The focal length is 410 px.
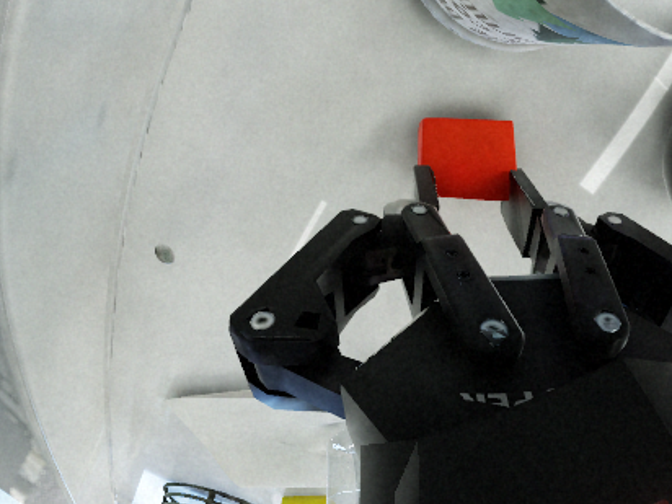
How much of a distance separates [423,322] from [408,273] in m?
0.042

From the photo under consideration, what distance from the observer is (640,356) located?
0.223 feet

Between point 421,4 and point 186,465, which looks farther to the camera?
point 186,465

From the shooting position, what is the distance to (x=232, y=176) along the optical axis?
20.7 cm

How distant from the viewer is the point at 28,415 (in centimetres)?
20.6

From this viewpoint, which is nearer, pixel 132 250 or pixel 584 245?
pixel 584 245

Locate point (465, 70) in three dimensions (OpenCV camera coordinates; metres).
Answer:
(0.057, -0.081, 0.162)

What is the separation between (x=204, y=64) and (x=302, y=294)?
0.460 ft

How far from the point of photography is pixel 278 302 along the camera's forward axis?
91 millimetres

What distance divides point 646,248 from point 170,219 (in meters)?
0.233

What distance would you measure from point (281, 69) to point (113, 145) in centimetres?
9.6

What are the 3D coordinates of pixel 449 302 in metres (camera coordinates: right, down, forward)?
(0.024, 0.011, 0.083)

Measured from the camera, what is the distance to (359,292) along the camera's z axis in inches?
4.98

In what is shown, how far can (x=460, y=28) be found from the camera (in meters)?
0.137

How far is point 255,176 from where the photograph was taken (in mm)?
205

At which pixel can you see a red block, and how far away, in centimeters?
(447, 142), 15.8 centimeters

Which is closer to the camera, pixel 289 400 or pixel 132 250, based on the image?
pixel 289 400

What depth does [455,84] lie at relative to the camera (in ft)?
0.544
